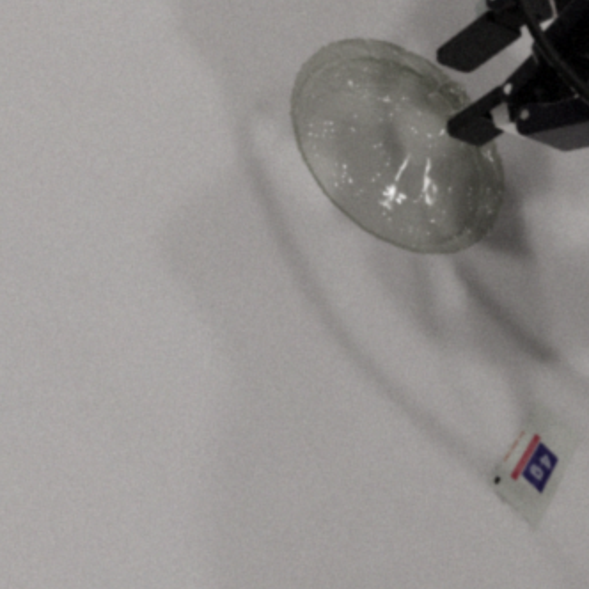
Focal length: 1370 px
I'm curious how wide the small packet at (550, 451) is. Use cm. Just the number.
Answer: 3.0
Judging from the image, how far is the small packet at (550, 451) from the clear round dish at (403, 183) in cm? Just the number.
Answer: 13.9
